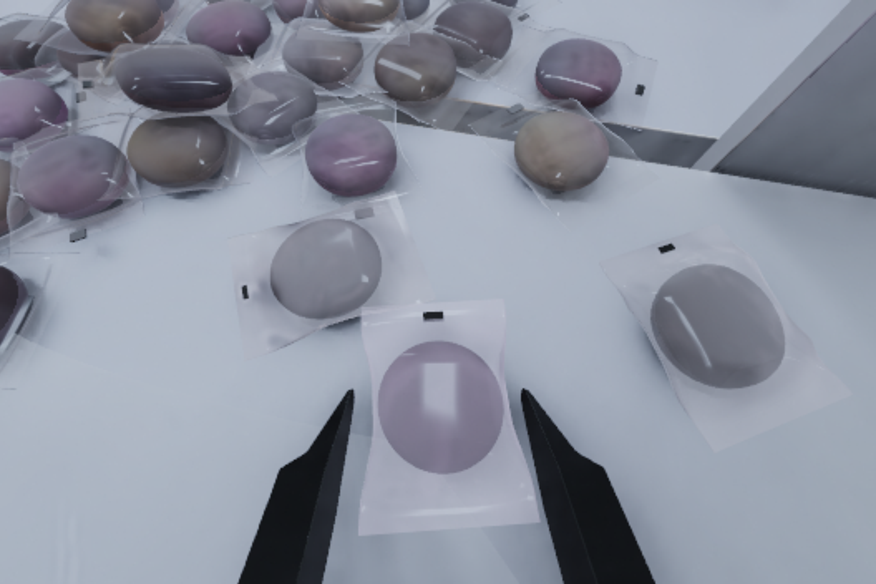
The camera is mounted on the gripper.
fingertip-to-surface at 788,249 distance: 18.2 centimeters
the surface at 90,352 sideways correction: 14.7 centimeters left
the surface at 90,352 approach depth from the jaw tips: 2.4 centimeters
